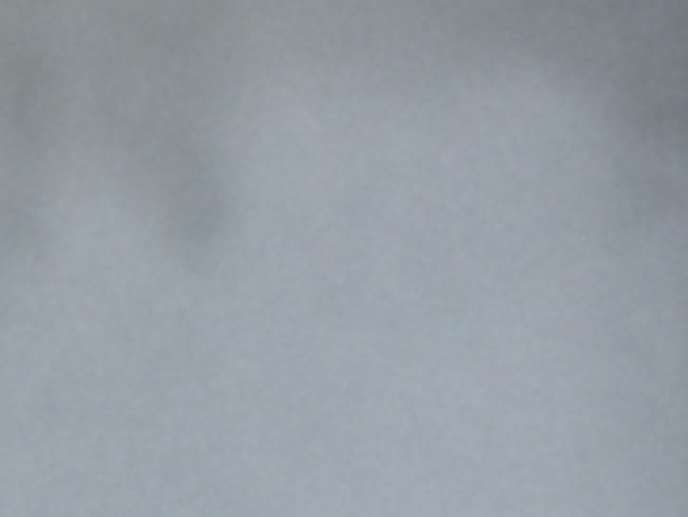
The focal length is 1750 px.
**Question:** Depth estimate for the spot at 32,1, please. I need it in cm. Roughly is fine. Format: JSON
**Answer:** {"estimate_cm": 19}

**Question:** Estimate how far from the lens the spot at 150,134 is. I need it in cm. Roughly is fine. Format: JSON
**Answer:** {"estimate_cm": 20}

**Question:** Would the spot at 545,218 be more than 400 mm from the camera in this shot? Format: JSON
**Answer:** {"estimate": false}

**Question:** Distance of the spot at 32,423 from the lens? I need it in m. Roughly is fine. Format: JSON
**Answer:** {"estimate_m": 0.20}

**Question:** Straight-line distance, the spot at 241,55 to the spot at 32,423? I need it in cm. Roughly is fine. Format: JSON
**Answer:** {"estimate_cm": 5}

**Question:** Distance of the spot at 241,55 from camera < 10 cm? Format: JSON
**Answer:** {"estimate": false}

